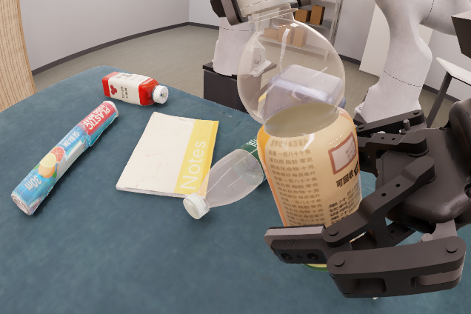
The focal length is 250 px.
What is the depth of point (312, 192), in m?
0.130
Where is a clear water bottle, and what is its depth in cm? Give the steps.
Location: (245, 162)
Endpoints: (221, 159), (245, 195)
Span in pixels = √((245 − 221)² + (195 − 159)²) = 43 px
Real span ≈ 6.1 cm
Distance = focal length × real span / span in pixels = 250 × 6.1 / 43 = 35.5 cm
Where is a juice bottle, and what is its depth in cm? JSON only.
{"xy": [275, 56], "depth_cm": 10.6}
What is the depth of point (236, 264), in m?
0.271
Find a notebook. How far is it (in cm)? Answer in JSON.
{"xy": [161, 151], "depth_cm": 41.1}
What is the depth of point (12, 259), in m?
0.183
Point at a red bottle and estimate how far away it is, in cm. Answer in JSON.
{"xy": [120, 87], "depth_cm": 52.5}
